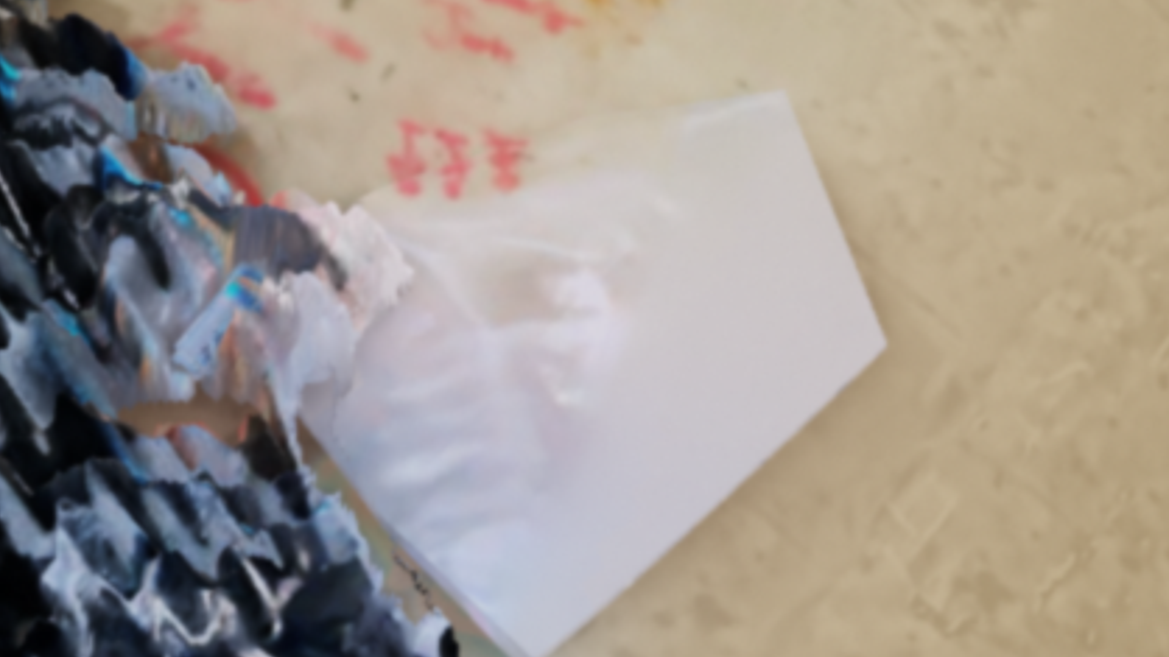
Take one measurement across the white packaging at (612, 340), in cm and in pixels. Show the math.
Real size ≈ 12.9 cm
Opposite edges: (454, 162), (741, 485)
Apparent size = sqrt((741 - 454)^2 + (485 - 162)^2) = 432 px
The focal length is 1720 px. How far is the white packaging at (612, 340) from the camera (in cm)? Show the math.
Distance = focal length * real size / apparent size = 1720 * 12.9 / 432 = 51.4 cm
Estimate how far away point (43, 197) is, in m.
0.468
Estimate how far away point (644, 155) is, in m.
0.532
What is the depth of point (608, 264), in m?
0.512
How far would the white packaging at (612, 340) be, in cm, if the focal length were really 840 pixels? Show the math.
Distance = focal length * real size / apparent size = 840 * 12.9 / 432 = 25.1 cm
